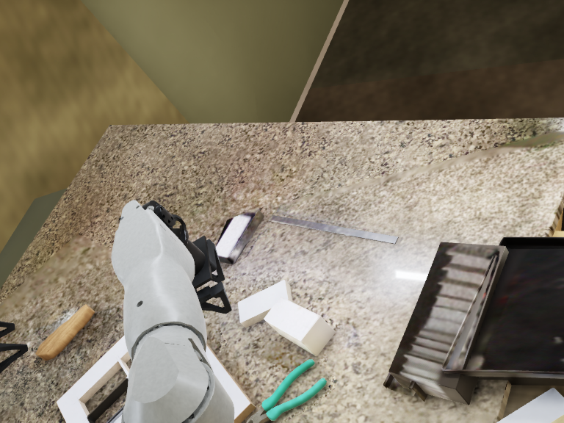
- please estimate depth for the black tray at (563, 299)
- 3.7 feet
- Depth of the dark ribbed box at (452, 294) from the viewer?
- 4.0 feet
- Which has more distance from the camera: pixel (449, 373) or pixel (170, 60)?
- pixel (170, 60)
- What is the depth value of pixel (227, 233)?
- 5.4 feet
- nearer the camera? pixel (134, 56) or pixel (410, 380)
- pixel (410, 380)
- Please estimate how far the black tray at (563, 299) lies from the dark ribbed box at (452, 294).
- 0.5 feet
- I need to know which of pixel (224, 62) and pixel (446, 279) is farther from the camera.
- pixel (224, 62)
